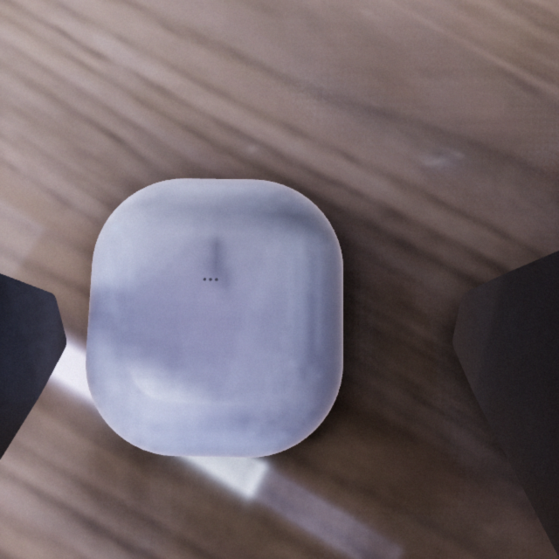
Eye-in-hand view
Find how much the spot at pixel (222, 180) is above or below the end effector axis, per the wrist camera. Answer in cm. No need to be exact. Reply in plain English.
That's 2 cm up, gripper frame.
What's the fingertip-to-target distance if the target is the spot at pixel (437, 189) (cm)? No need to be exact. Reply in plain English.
Looks like 5 cm.
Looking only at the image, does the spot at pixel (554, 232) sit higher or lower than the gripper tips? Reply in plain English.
In the image, the spot at pixel (554, 232) appears higher than the gripper tips.
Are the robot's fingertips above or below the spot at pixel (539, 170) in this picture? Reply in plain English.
In the picture, the robot's fingertips are below the spot at pixel (539, 170).
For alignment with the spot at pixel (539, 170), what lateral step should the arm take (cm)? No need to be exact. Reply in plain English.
Roughly 6 cm to the right for the spot at pixel (539, 170).
